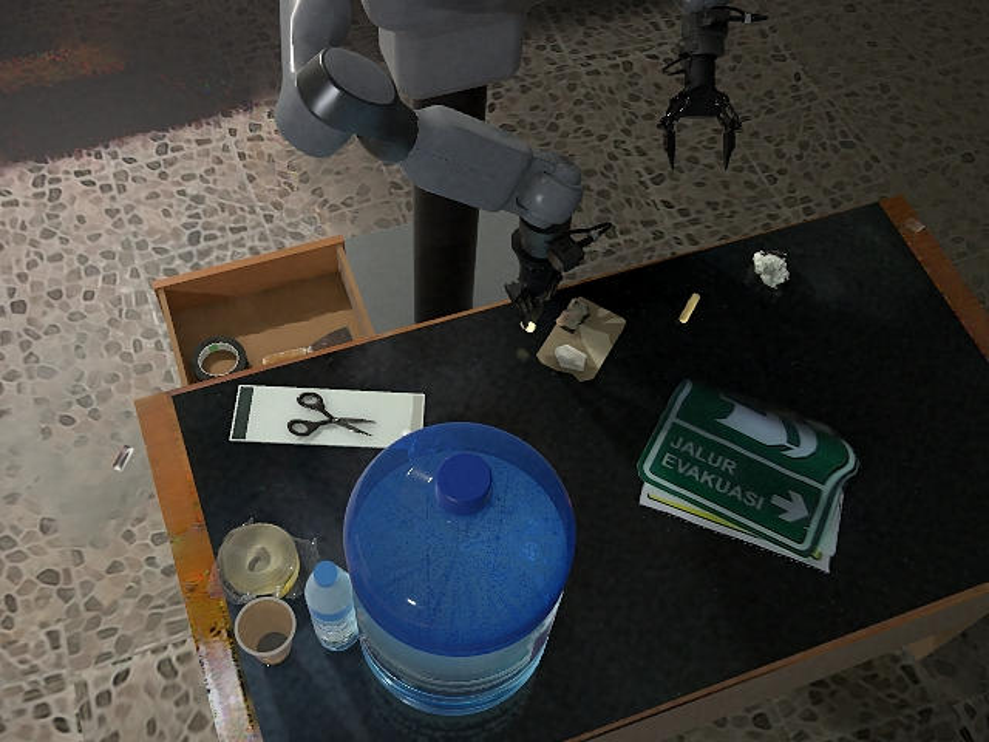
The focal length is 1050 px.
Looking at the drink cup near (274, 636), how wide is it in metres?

0.08

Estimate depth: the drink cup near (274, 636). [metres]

1.37

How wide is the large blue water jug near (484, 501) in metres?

0.25

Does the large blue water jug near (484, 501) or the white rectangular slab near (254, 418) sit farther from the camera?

white rectangular slab

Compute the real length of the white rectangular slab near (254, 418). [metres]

0.30

